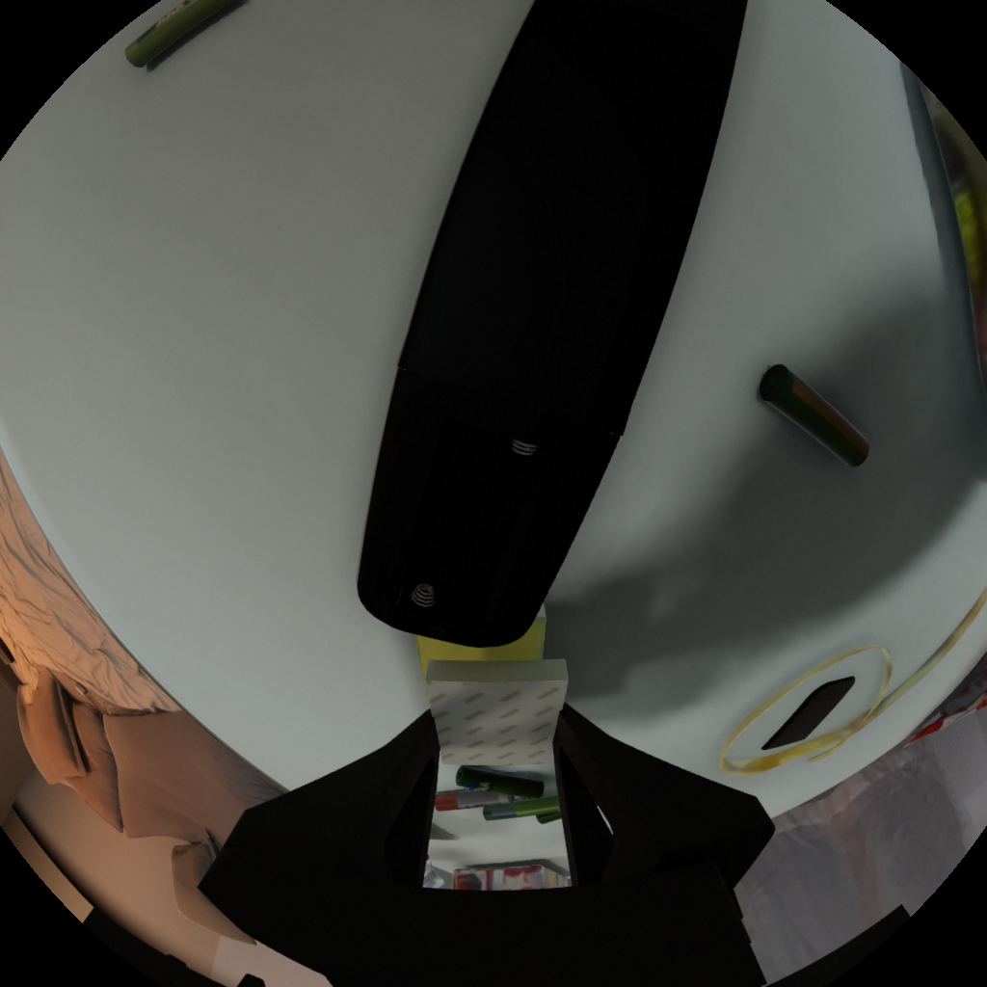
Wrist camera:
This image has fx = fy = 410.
* **the green battery @ (487, 777) in-plane gripper correction:** 4 mm left / 67 mm down
* **measured fingertip distance to the yellow ribbon @ (745, 769):** 197 mm
* **the green battery @ (487, 777) camera distance:** 158 mm
